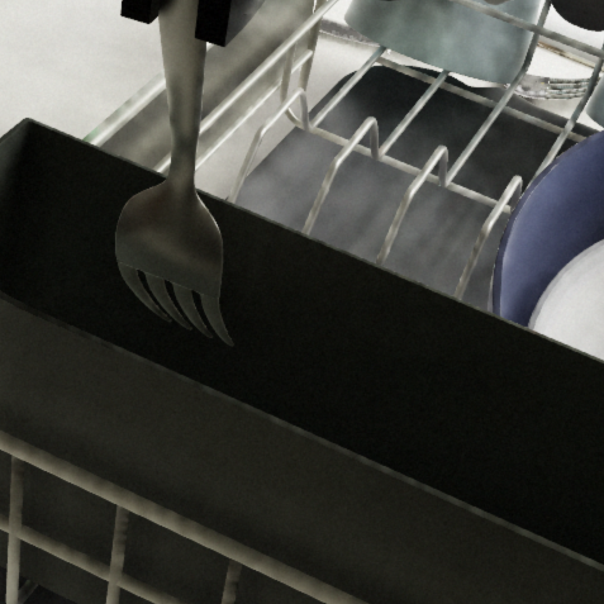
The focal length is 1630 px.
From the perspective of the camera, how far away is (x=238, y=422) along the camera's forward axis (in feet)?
1.237

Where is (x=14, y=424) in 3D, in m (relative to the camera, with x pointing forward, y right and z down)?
(0.414, -0.072, 0.031)

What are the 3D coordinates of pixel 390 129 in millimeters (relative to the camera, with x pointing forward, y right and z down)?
(730, 40, -78)

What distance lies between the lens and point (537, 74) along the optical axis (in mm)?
842

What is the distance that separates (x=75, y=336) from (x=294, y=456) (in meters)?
0.059

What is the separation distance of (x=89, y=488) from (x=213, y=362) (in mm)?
75

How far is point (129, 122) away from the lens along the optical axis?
53.7 centimetres

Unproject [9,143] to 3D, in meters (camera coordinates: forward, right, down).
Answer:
(0.439, -0.079, -0.043)

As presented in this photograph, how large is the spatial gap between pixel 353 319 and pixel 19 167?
103 mm

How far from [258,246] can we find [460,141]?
0.316m

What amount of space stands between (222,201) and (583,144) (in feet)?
0.447

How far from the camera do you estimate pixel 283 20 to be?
64.6 cm

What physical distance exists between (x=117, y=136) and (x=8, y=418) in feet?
0.475

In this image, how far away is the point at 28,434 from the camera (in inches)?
16.29

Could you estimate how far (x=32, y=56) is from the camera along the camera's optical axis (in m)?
0.763

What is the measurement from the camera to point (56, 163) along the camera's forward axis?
1.472ft

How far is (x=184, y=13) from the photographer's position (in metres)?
0.339

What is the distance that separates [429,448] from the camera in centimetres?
44.4
